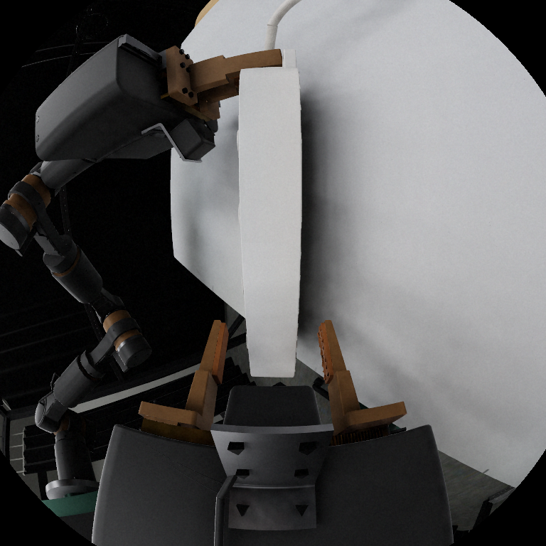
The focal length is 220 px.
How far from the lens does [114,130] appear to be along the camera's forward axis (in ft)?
0.323

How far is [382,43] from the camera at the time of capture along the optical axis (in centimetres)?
7.3

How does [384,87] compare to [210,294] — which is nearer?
[384,87]

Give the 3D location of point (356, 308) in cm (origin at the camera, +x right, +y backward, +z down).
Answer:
(5.7, -14.5, 2.5)

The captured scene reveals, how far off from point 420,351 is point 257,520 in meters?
0.124

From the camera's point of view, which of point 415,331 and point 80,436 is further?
point 80,436

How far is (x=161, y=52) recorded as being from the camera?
0.075 meters

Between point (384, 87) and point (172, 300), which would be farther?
point (172, 300)

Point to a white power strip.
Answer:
(269, 185)

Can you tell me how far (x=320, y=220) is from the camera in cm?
15.3

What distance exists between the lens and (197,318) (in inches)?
72.44

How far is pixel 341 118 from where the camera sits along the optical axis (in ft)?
0.382

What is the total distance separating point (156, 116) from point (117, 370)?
4.739ft

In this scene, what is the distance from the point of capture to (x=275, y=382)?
5.464ft

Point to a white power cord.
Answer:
(272, 28)

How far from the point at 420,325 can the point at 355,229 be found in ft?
0.236

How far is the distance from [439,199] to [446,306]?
0.188 feet

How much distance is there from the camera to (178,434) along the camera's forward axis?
0.219ft

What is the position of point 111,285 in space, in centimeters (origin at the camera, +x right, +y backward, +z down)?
(-108.9, -123.6, 8.4)
